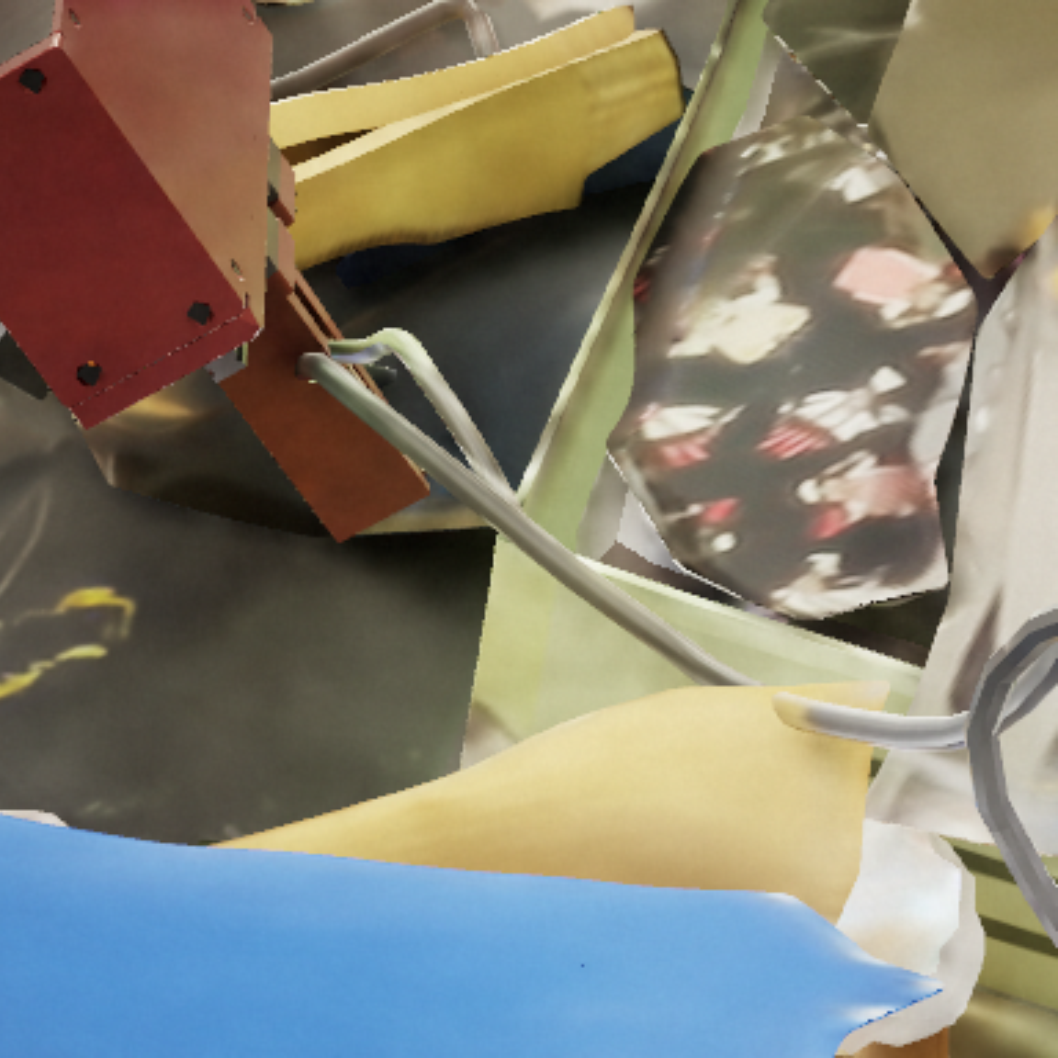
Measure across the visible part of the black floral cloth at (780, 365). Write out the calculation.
Actual size ≈ 7.0 cm
Edge pixels: (634, 349), (961, 385)
Size in pixels = sqrt((961 - 634)^2 + (385 - 349)^2) = 329 px
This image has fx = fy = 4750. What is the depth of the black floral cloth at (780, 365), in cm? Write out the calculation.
Distance = focal length * actual size / size in pixels = 4750 * 7.0 / 329 = 101.1 cm
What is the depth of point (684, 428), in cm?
97.5
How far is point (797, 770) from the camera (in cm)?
85.9
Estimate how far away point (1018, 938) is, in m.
0.962
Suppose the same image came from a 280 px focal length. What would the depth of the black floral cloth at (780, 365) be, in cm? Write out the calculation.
Distance = focal length * actual size / size in pixels = 280 * 7.0 / 329 = 6.0 cm
